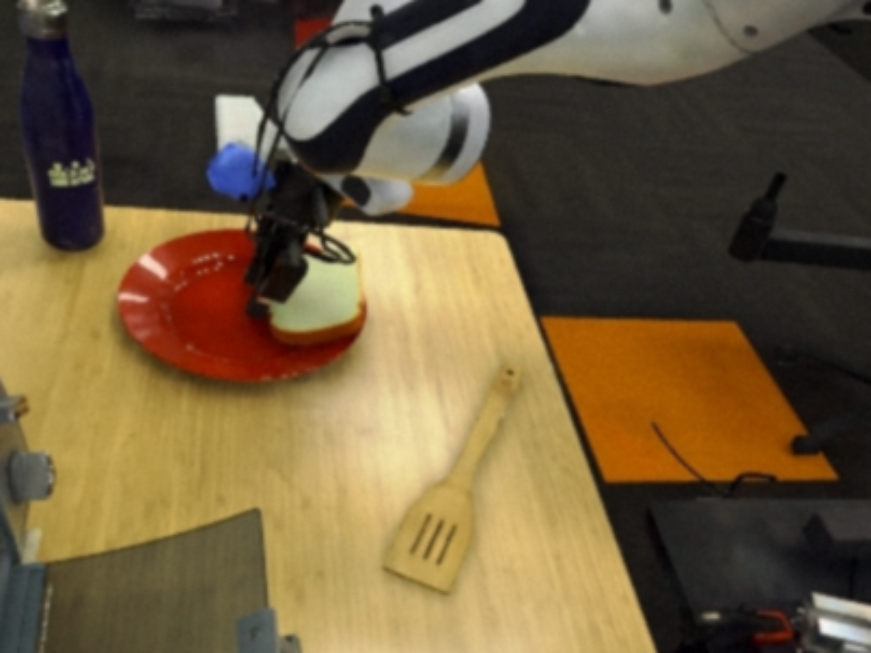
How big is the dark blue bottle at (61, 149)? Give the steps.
Physical size ≈ 22.1 cm
Edge pixels: (45, 39), (76, 251)
Size in the image = sqrt((76 - 45)^2 + (251 - 39)^2) = 214 px
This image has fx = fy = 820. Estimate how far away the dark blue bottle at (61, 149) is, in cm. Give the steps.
Distance from the camera = focal length * physical size / size in the image = 820 * 22.1 / 214 = 84.7 cm
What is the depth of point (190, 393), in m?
0.785
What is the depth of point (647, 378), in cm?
220.4
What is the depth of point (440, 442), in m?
0.783
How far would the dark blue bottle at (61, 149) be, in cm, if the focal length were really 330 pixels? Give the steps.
Distance from the camera = focal length * physical size / size in the image = 330 * 22.1 / 214 = 34.1 cm
